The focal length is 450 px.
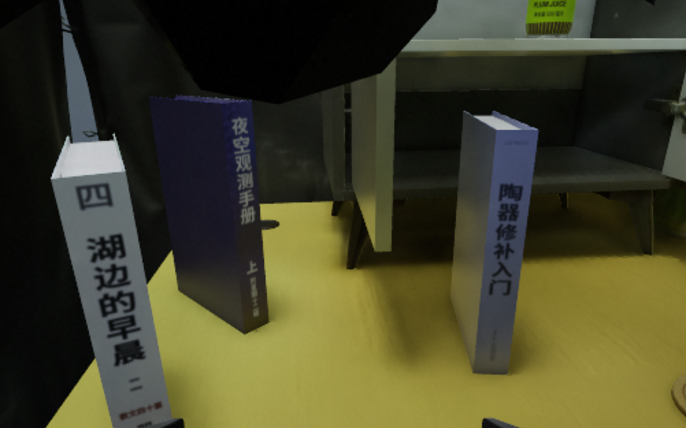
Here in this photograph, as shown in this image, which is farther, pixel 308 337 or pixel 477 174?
pixel 308 337

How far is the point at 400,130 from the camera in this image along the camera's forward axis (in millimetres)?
924

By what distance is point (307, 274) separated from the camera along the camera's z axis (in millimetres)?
688

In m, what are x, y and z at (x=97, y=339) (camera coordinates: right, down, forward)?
(-0.146, 0.075, 0.266)

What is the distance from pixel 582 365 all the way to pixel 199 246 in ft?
1.498

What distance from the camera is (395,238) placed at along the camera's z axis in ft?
2.709

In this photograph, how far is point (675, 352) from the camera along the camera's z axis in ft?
1.613

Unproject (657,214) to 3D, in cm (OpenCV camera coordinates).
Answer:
(56.0, 0.1, 80.2)

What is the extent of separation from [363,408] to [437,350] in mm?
123

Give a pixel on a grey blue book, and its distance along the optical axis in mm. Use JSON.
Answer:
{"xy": [488, 208], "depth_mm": 408}

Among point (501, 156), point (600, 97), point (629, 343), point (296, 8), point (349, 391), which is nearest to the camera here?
point (296, 8)

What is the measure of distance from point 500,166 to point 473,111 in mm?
570

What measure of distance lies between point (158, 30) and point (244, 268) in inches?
19.98

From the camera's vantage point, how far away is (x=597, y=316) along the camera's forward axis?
0.563 meters

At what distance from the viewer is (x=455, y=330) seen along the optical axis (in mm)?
538

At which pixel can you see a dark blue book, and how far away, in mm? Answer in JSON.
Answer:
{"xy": [230, 275], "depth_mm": 522}

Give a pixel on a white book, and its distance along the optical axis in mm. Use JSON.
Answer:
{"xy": [99, 214], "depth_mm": 249}

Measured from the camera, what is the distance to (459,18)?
87.2 cm

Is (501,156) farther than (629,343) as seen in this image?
No

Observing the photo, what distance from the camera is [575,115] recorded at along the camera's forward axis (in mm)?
942
